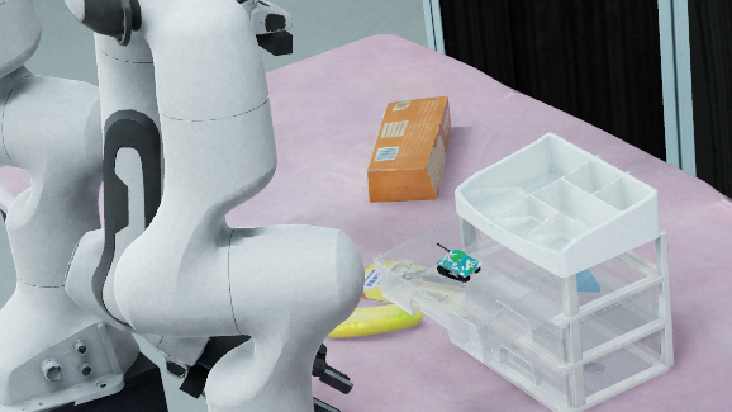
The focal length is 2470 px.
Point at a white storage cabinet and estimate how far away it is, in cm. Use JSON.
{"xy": [503, 318], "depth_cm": 276.6}
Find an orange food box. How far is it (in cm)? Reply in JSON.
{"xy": [400, 151], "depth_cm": 337.9}
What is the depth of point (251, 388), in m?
2.551
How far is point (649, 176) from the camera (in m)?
3.359
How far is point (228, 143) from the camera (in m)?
2.420
